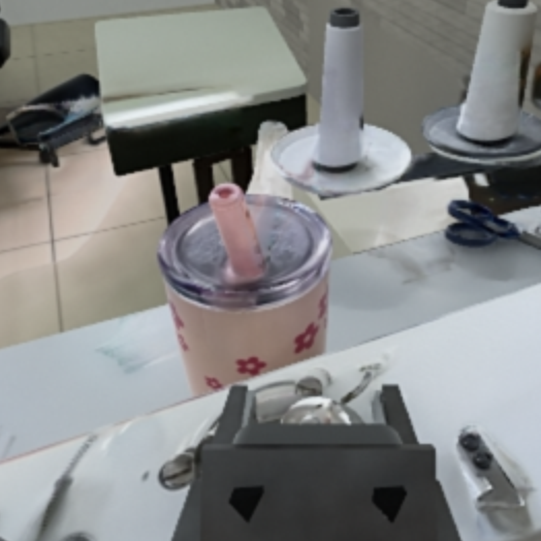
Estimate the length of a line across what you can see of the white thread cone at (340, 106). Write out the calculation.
Physical size ~ 12.8 cm
Edges: (340, 8), (340, 174)
Apparent size = 174 - 8 = 166 px
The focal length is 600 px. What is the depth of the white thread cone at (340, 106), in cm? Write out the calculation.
Distance from the camera = focal length * physical size / apparent size = 600 * 12.8 / 166 = 46.3 cm
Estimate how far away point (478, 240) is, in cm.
61.5
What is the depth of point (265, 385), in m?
0.203
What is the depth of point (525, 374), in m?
0.200
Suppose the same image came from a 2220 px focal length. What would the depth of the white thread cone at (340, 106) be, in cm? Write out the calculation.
Distance from the camera = focal length * physical size / apparent size = 2220 * 12.8 / 166 = 171.2 cm
